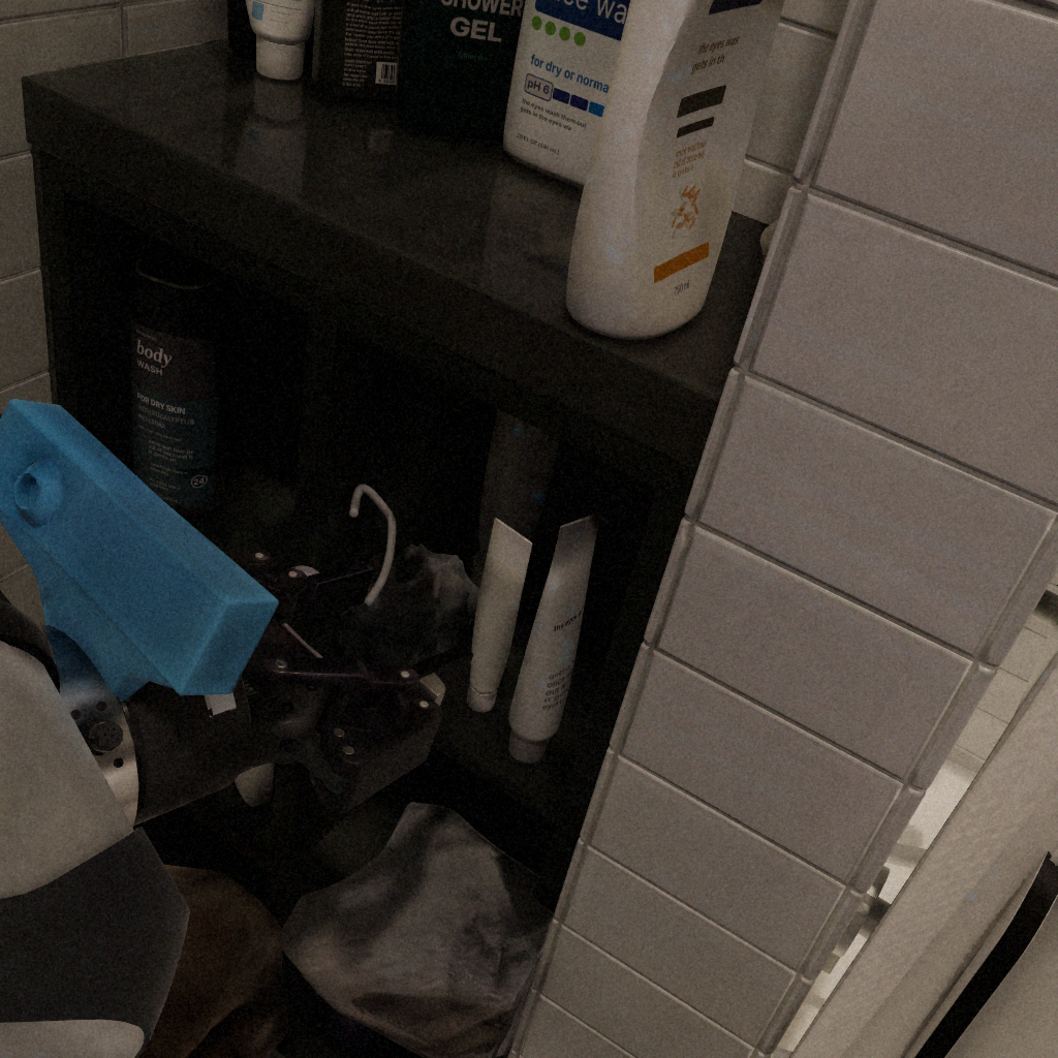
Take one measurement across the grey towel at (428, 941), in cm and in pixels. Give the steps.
Actual size ~ 14.8 cm
Edge pixels: (365, 1025), (499, 850)
Size in pixels = sqrt((499 - 365)**2 + (1025 - 850)**2) = 220 px
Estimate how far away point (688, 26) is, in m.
0.442
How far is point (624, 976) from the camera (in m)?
0.667
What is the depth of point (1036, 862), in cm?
57.0
